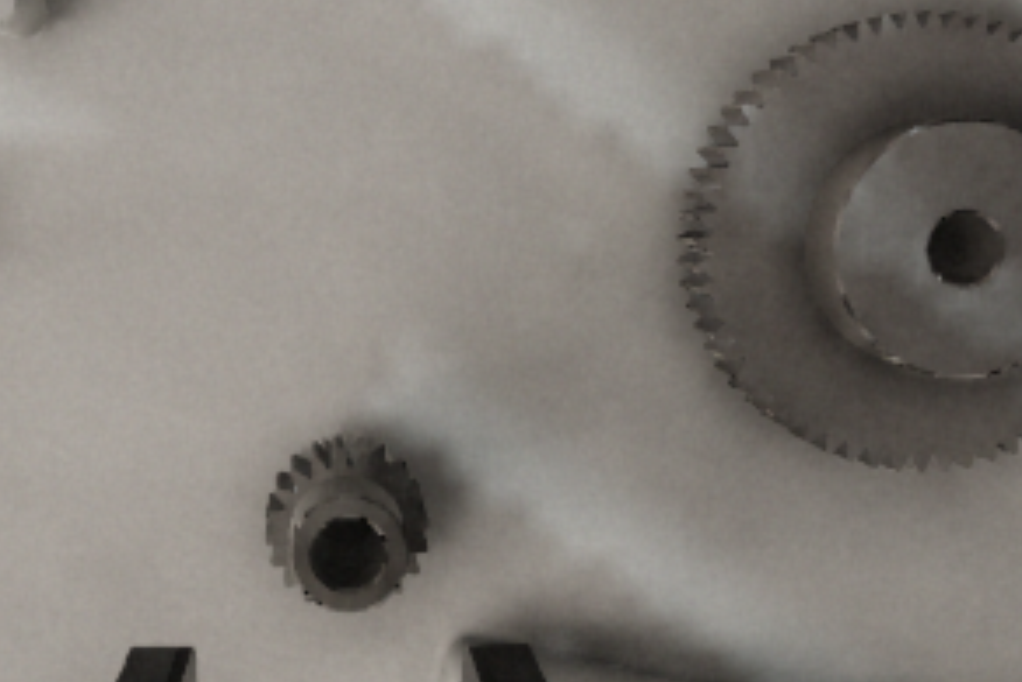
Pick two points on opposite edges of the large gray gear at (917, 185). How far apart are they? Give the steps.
Actual span ≈ 6.1 cm
Endpoints: (917, 13), (917, 472)
Apparent span = 472 - 13 = 459 px
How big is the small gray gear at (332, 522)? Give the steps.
Actual span ≈ 2.2 cm
Endpoints: (266, 522), (429, 522)
Apparent span = 429 - 266 = 163 px
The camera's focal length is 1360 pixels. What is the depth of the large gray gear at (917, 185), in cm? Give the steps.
Depth = focal length × actual span / apparent span = 1360 × 6.1 / 459 = 18.1 cm
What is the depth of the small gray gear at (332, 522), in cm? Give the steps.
Depth = focal length × actual span / apparent span = 1360 × 2.2 / 163 = 18.4 cm
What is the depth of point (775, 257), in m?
0.18
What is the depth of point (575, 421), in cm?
19.3
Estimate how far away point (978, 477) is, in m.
0.19
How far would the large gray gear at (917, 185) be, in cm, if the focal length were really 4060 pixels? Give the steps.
Depth = focal length × actual span / apparent span = 4060 × 6.1 / 459 = 54.0 cm
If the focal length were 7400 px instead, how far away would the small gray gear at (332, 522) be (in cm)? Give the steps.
Depth = focal length × actual span / apparent span = 7400 × 2.2 / 163 = 99.9 cm
